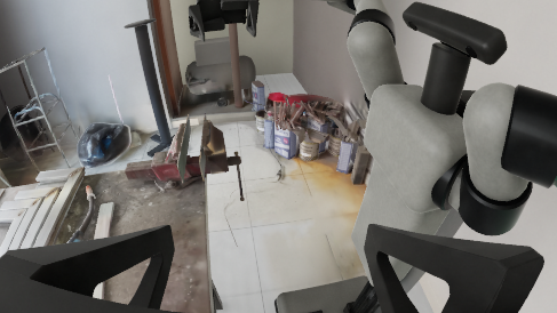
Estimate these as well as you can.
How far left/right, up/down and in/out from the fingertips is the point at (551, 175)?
In gripper coordinates, the offset from the fingertips to the point at (551, 175) is 241 millimeters right, 18 millimeters up and 25 millimeters forward.

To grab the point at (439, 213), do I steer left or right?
Relative to my fingers, the point at (439, 213) is on my right.

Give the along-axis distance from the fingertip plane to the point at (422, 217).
In the gripper's forward direction, the gap from the tips to the point at (422, 217) measures 226 millimeters.

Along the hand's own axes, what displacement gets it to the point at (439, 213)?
Measured from the fingertips in the gripper's frame, the point at (439, 213) lies 282 millimeters right, 115 millimeters down and 229 millimeters forward.

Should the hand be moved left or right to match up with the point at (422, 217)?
To line up with the point at (422, 217), the gripper must shift right.

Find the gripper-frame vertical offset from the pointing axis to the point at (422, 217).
In gripper coordinates, the vertical correction needed to align with the point at (422, 217) is 119 millimeters down.

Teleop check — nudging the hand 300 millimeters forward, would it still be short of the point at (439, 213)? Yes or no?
no

